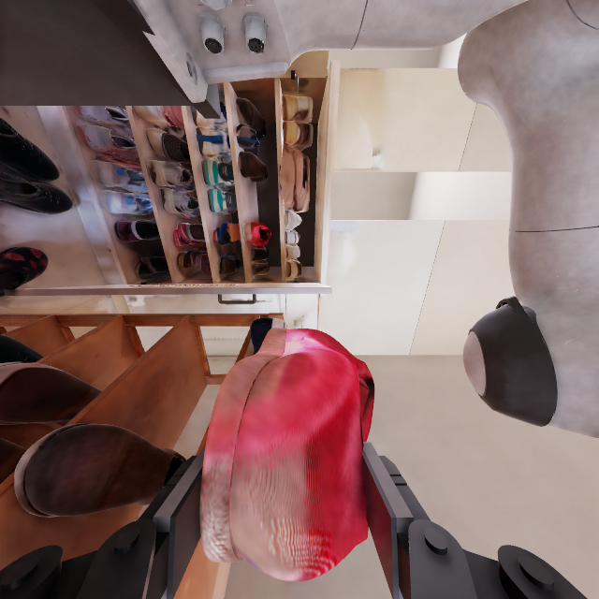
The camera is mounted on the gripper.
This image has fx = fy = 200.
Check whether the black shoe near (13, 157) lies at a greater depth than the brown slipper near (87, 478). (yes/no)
yes

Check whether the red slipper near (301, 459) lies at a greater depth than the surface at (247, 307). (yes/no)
no

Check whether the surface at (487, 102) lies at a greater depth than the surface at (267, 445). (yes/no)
yes

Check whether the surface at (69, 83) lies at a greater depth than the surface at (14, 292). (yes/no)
no

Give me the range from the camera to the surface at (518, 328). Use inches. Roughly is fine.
roughly 7 in

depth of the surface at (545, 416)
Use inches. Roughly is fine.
roughly 6 in

